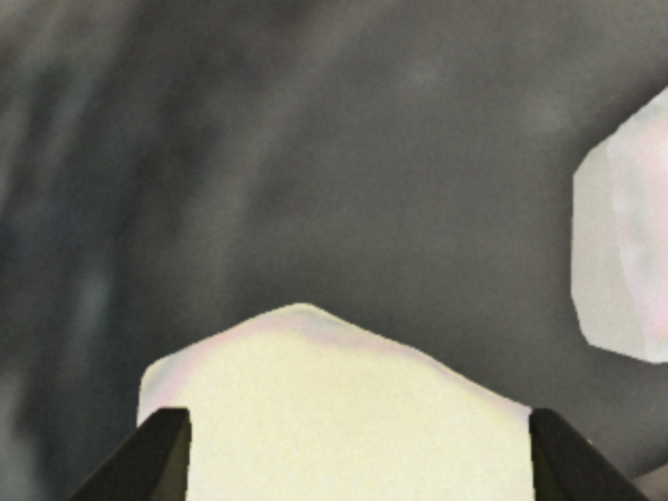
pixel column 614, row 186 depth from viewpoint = 14 centimeters
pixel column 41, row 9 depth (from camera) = 10 centimeters
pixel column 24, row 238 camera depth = 13 centimeters
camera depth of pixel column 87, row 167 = 13 centimeters
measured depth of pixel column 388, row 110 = 15 centimeters
